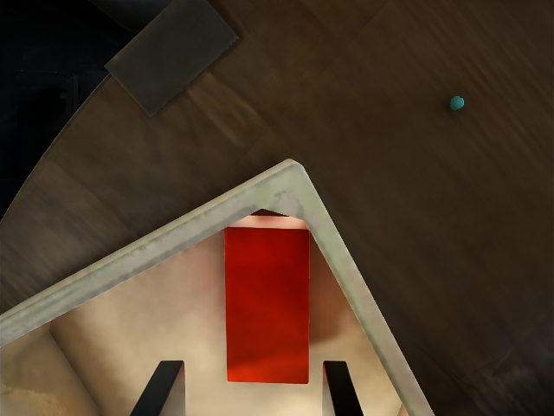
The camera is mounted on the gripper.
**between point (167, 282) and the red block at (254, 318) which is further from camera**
point (167, 282)

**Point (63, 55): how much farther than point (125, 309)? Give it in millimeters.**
1003 mm

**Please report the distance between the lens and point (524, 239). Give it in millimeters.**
189 mm

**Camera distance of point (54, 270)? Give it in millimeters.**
190 mm

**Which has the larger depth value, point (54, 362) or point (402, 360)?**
point (54, 362)

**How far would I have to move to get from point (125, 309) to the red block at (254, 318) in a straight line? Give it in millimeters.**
63 mm

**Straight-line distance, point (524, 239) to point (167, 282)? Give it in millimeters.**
152 mm

